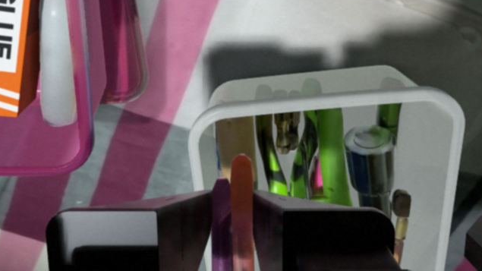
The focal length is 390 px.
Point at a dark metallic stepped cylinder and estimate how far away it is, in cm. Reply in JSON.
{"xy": [360, 144], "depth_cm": 25.5}
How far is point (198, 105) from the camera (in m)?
0.277
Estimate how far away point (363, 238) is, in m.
0.100
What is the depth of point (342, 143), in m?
0.261
